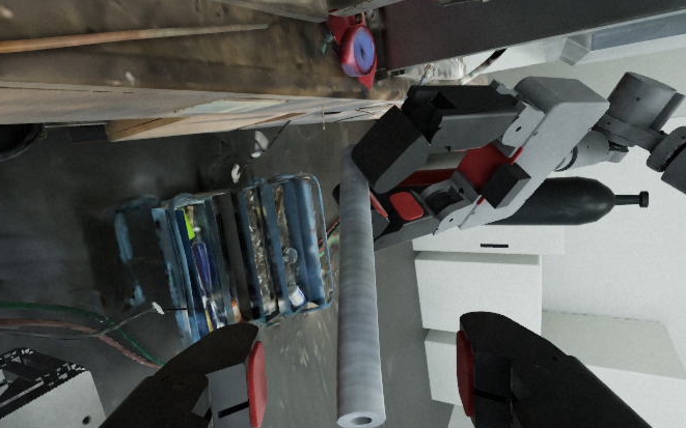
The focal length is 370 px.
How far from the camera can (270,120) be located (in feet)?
3.136

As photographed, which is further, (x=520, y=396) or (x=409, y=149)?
(x=409, y=149)

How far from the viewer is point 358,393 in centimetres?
17.5

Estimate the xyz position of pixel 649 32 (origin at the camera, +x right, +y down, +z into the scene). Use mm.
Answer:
(449, -266, 536)

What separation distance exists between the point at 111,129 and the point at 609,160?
0.844 m

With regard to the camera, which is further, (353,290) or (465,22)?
(465,22)

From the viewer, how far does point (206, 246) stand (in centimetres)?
90.0

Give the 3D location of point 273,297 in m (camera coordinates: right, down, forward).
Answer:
(-0.225, 0.273, 1.202)

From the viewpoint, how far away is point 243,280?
1215mm

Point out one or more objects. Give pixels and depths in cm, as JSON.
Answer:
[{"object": "light grey tube", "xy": [368, 402], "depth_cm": 17.2}, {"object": "blue toolbox", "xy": [261, 282], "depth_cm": 116.4}, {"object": "red pressure gauge", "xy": [356, 43], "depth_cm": 55.7}]

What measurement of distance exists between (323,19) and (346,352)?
456mm

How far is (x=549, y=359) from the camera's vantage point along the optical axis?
0.458 ft

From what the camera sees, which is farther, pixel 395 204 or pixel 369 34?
pixel 369 34

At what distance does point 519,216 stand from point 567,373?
59.83 inches

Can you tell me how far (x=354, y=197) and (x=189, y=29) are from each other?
8.47 inches

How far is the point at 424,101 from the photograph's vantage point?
28.6 centimetres

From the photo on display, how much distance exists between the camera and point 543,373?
0.130 m

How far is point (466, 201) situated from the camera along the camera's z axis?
15.79 inches
